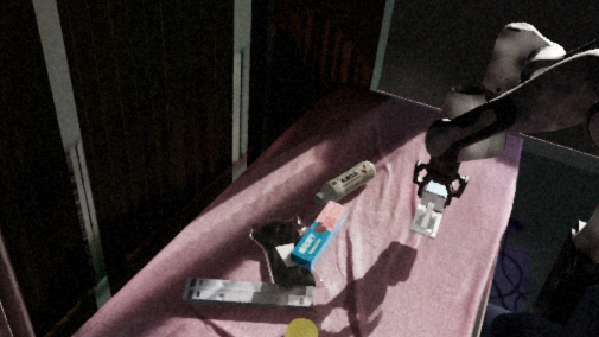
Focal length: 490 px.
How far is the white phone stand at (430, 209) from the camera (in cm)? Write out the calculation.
Real size: about 11.3 cm
Edges: (421, 234), (436, 193)
Apparent size = sqrt((436 - 421)^2 + (234 - 193)^2) = 44 px
Depth = focal length * real size / apparent size = 490 * 11.3 / 44 = 125.8 cm
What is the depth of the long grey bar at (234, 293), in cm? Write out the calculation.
Real size: about 28.8 cm
Edges: (184, 290), (313, 299)
Apparent size = sqrt((313 - 184)^2 + (299 - 290)^2) = 129 px
Depth = focal length * real size / apparent size = 490 * 28.8 / 129 = 109.4 cm
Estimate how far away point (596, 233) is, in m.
1.283
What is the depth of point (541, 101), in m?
0.848
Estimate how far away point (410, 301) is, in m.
1.150
